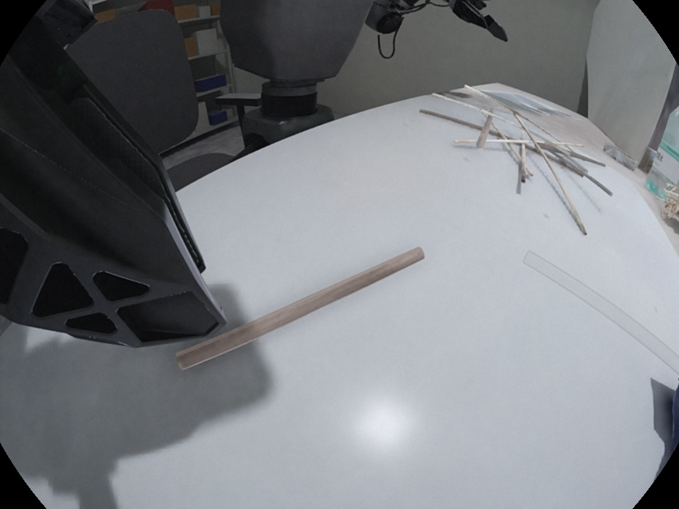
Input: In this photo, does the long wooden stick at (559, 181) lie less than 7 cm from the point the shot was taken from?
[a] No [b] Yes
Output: a
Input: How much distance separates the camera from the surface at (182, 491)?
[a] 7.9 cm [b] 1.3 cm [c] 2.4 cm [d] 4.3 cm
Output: d
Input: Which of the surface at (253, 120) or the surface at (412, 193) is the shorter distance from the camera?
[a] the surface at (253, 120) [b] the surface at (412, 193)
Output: b
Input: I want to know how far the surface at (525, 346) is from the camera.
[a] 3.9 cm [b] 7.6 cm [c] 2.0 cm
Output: b
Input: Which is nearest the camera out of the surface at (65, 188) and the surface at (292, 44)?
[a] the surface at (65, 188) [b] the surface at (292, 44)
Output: a
